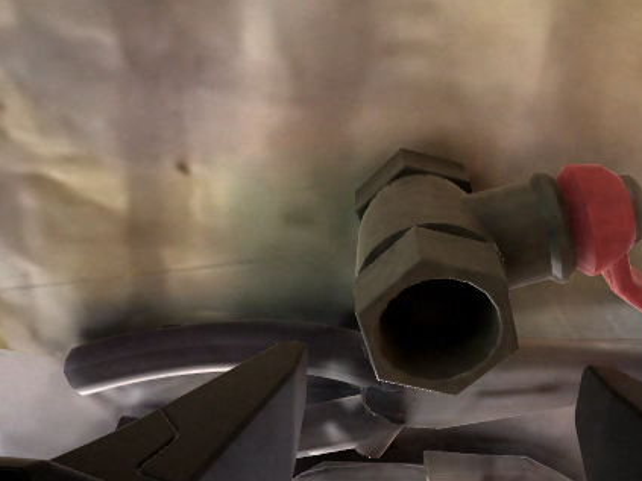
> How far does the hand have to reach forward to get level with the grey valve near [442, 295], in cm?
approx. 2.1 cm
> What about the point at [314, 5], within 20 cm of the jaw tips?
yes
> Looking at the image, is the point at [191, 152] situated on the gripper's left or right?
left
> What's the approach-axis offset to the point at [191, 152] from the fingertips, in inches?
approx. 2.2 in
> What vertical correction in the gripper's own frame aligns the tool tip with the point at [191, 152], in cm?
up by 2.7 cm
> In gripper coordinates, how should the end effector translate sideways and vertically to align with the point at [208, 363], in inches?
left by 2.1 in, down by 1.0 in
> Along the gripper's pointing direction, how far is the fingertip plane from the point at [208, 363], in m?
approx. 0.055 m
